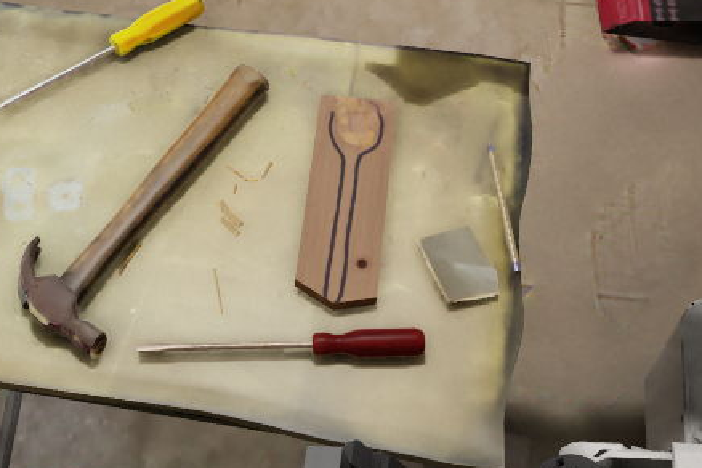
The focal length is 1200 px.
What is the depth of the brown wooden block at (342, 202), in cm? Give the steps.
Physical size ≈ 7.2 cm
Opposite edges: (306, 199), (385, 207)
Size in the image = √((385 - 306)² + (207 - 199)²) = 79 px
Depth = focal length × physical size / size in the image = 1200 × 7.2 / 79 = 109.4 cm
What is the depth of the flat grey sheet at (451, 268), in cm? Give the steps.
Physical size ≈ 5.4 cm
Opposite edges: (432, 277), (485, 254)
Size in the image = √((485 - 432)² + (277 - 254)²) = 58 px
Depth = focal length × physical size / size in the image = 1200 × 5.4 / 58 = 111.7 cm
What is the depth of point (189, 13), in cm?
121.5
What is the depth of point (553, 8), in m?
2.083
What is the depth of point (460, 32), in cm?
207.1
